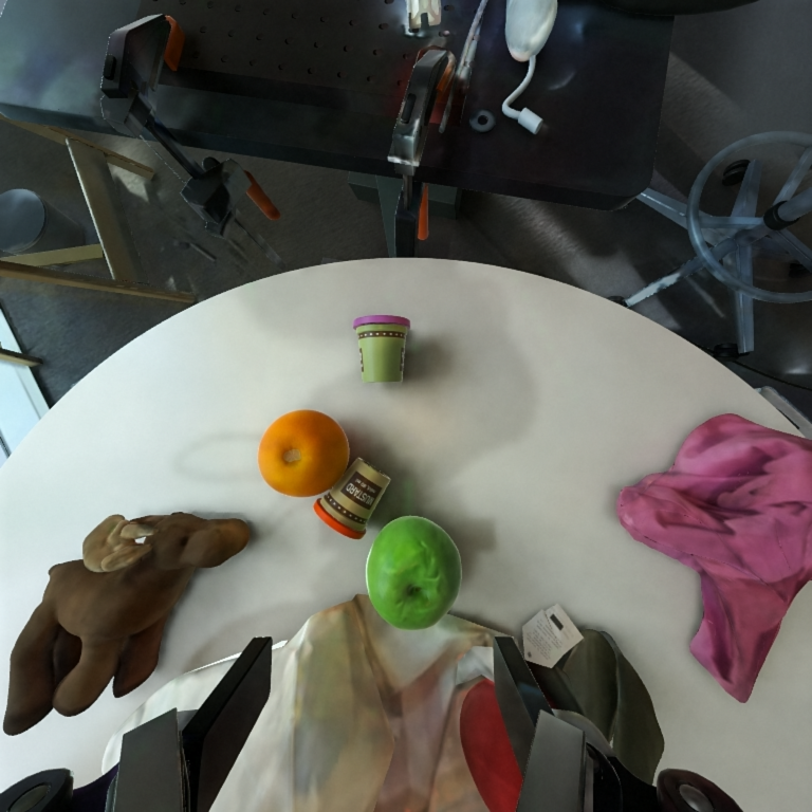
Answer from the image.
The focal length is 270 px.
Q1. The white rounded gadget at x=535, y=20, left or right of the fingertips, and how much, in millimetres? Return JSON. Count left as positive.
A1. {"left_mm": -105}

Q2. How far are the gripper fingertips from the brown plush toy at x=110, y=635, in millimetres? Return JSON.
A2. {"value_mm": 263}

Q3. Q: lateral offset of the green container at x=383, y=349 from the end effector's fingertips. Use millimetres. Return JSON. Count left as positive.
A3. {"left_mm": 11}

Q4. How far must the arm move sideways so the gripper is aligned with the pink cloth at x=726, y=492, in millimetres? Return JSON. Positive means left.
A4. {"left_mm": -272}

Q5. How far left or right of the fingertips is the orange at x=287, y=461, in millimetres? Return JSON. Count left as positive.
A5. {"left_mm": 84}

Q6. Compute the lateral displacement of the green toy fruit at x=427, y=559 from the center of the fingertips. Use millimetres. Return JSON. Use signs: + is left.
A6. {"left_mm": -24}

Q7. I want to know the distance between the gripper fingertips and the spot at x=332, y=17. Use millimetres. Return JSON.
A7. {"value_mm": 446}

